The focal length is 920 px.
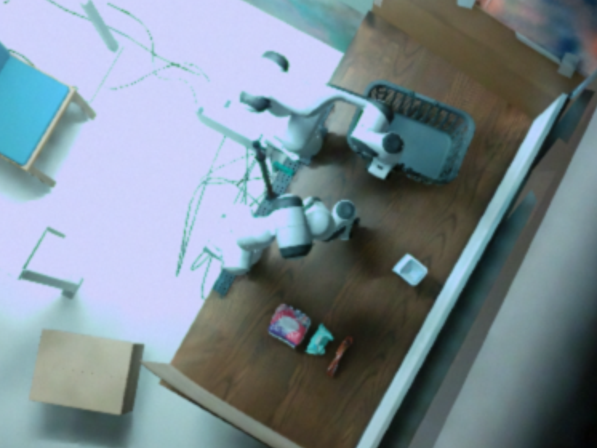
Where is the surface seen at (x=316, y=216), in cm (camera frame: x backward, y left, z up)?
(-307.8, -5.9, 2.4)

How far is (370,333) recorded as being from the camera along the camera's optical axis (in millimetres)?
3657

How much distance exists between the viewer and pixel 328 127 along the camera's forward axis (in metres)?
3.771

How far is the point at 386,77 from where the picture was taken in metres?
3.799

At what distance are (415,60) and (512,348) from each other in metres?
2.016

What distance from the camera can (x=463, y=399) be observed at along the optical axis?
227.8cm

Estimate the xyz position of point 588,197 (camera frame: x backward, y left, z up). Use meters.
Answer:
(-2.052, -0.638, 0.058)

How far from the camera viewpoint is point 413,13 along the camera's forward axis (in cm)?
358.7

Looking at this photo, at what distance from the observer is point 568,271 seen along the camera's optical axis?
188.3cm

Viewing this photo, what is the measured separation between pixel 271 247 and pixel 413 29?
104.6cm

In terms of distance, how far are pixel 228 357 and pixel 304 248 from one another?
32.27 inches

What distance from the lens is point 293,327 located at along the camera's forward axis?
3607mm

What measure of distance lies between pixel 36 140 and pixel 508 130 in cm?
202.2

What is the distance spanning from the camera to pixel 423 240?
3706 mm

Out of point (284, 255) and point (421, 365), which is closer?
point (284, 255)

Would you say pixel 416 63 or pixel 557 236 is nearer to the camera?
pixel 557 236

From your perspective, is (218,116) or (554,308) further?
(218,116)

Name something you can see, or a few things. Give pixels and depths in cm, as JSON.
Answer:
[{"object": "grey plastic basket", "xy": [426, 165], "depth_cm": 372.0}]
